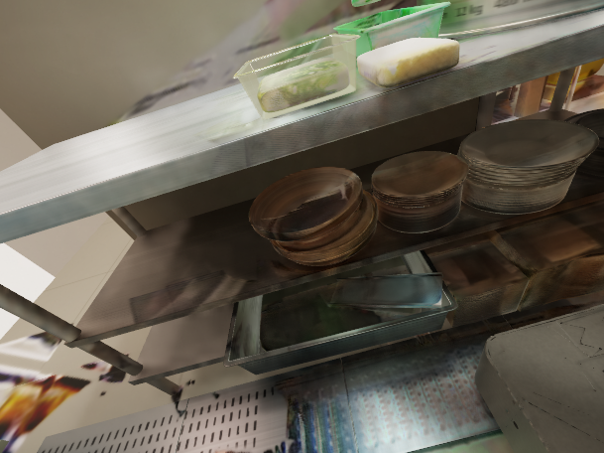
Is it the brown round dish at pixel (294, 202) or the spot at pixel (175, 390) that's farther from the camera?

The spot at pixel (175, 390).

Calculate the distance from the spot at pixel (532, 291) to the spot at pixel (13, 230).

102.4 centimetres.

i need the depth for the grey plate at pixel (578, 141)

49.4 centimetres.

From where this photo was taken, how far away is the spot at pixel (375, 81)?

37.4 centimetres.

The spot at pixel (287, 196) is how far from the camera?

72.4 centimetres.

